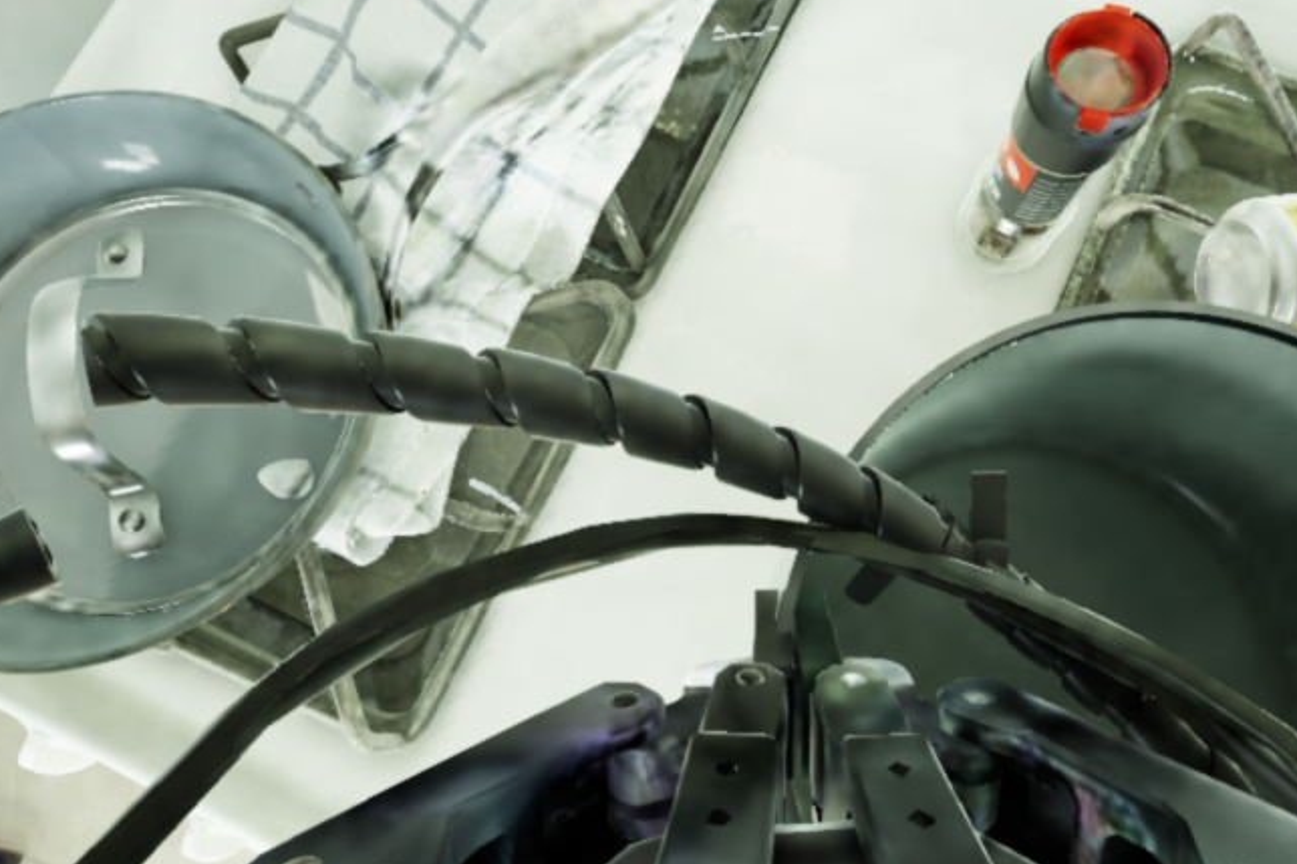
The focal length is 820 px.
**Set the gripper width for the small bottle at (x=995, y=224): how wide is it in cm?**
3.6 centimetres

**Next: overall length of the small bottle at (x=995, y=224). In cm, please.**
11.7 centimetres

